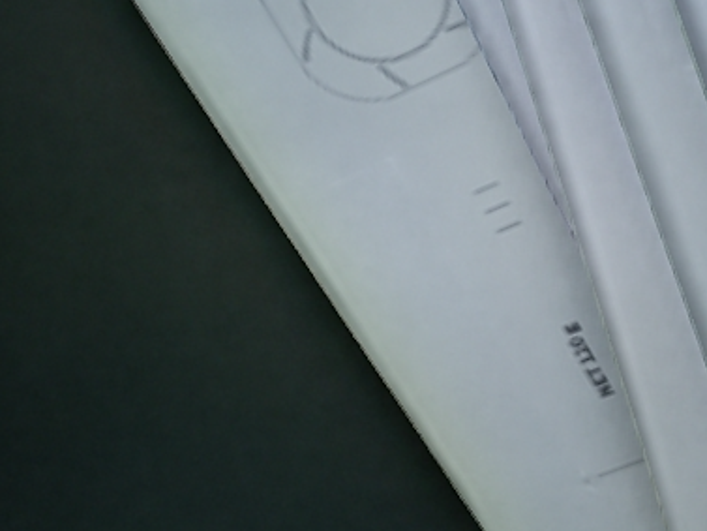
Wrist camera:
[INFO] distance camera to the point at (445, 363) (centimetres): 23.5
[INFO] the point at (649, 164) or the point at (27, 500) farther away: point at (27, 500)
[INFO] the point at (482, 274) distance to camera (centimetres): 22.5
